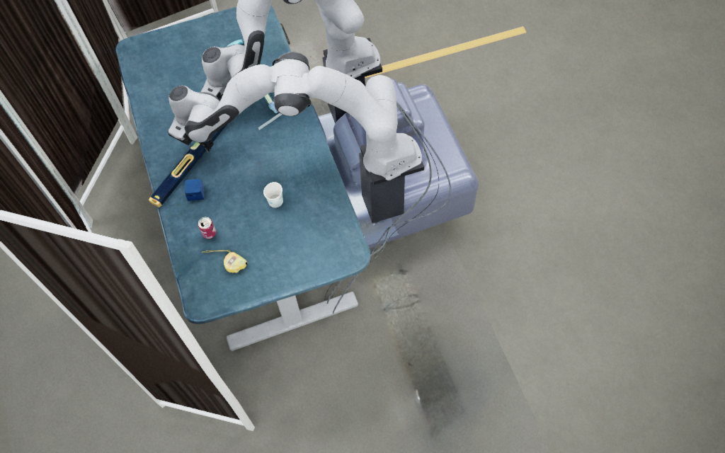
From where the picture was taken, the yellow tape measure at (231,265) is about 9.3 ft away.
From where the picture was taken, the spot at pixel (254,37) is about 9.1 ft away.
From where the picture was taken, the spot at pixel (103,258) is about 6.3 ft away.
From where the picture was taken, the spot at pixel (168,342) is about 8.1 ft away.
